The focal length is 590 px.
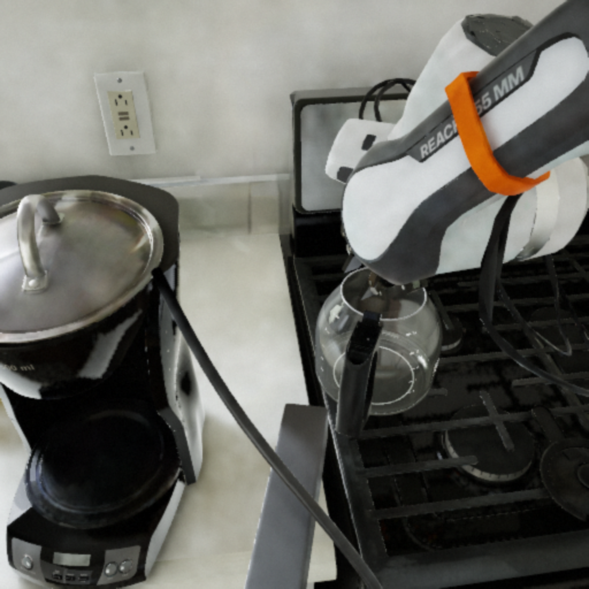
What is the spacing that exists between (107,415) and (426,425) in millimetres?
375

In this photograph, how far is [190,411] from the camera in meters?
0.678

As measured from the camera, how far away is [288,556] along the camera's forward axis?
23.2 cm

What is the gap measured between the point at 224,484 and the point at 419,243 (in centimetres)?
42.8

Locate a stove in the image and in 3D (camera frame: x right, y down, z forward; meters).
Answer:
(480, 560), at (0.181, 0.259, 0.578)

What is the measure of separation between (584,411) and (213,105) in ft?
2.292

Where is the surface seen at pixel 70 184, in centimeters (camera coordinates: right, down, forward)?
(-22.0, -10.8, 58.6)

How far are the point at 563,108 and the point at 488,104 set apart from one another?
0.043m

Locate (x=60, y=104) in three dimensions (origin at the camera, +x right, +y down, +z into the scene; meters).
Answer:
(-0.365, -0.297, 0.927)

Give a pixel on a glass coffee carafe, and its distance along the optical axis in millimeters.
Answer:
(406, 341), 648 millimeters

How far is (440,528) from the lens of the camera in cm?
65.0

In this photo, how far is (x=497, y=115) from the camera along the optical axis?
299mm

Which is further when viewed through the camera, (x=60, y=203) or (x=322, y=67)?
(x=322, y=67)

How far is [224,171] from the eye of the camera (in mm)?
1034

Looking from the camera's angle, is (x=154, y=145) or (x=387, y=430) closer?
(x=387, y=430)

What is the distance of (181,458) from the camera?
0.651m

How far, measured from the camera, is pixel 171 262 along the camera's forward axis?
0.501 metres

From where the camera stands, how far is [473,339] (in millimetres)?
901

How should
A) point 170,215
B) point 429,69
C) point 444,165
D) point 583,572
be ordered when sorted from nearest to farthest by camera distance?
point 444,165
point 429,69
point 170,215
point 583,572
